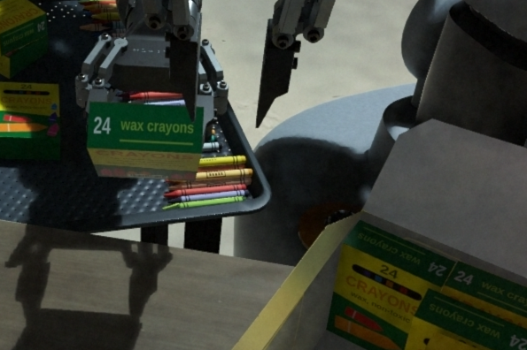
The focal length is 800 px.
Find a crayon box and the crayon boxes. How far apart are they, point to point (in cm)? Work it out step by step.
Crayon box: at (128, 126), depth: about 47.5 cm
Crayon boxes: at (493, 287), depth: about 49.4 cm
Difference in the image plane: about 24.3 cm
Depth difference = 49.4 - 47.5 = 1.9 cm
Straight-line distance = sqrt(difference in the image plane^2 + depth difference^2) = sqrt(24.3^2 + 1.9^2) = 24.4 cm
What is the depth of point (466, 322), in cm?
48.0
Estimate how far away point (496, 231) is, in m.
0.518
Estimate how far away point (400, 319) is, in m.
0.537
